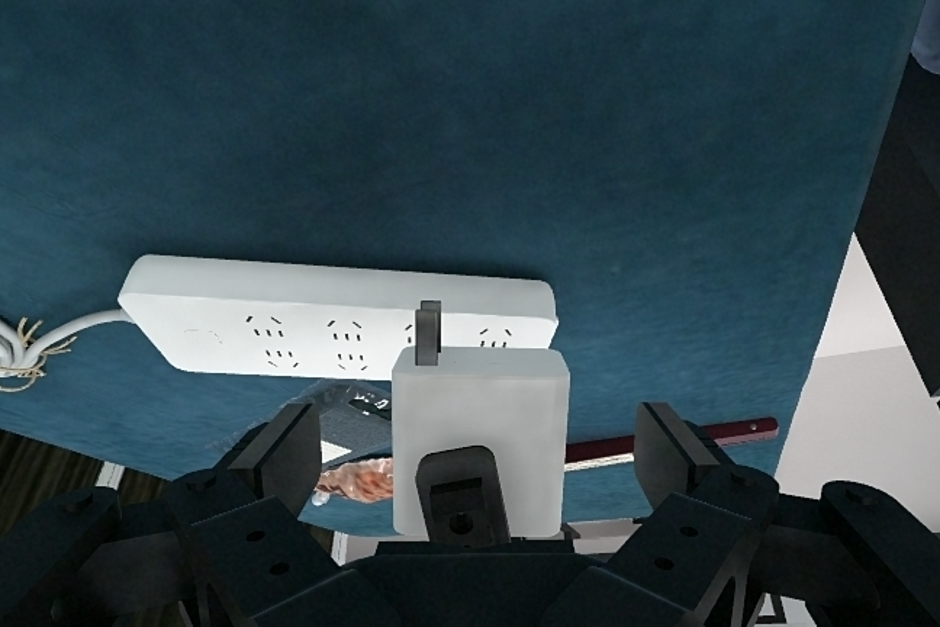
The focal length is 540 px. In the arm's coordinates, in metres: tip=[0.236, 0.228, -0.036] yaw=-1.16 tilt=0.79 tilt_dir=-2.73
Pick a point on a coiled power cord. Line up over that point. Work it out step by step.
Coiled power cord: at (3, 349)
Where the gripper would land: (480, 379)
Offset right in the picture ≈ -0.306 m
Offset up in the picture ≈ -0.170 m (as if seen from straight overhead; perspective puts the point's pixel above the landing spot)
Picture right, in the arm's axes = (cos(yaw), sin(yaw)) = (cos(-1.16), sin(-1.16)) = (0.399, -0.917)
Picture up, in the arm's axes = (-sin(yaw), cos(yaw)) = (0.917, 0.399)
Move = offset right × picture right + offset up × picture up = -0.306 × (0.399, -0.917) + (-0.170) × (0.917, 0.399) = (-0.278, 0.213) m
New position = tip + move = (0.236, 0.228) + (-0.278, 0.213) = (-0.042, 0.441) m
Distance to move = √((-0.278)² + 0.213²) = 0.350 m
Lined up before moving (within 0.02 m)? 0.350 ≥ 0.02, so no
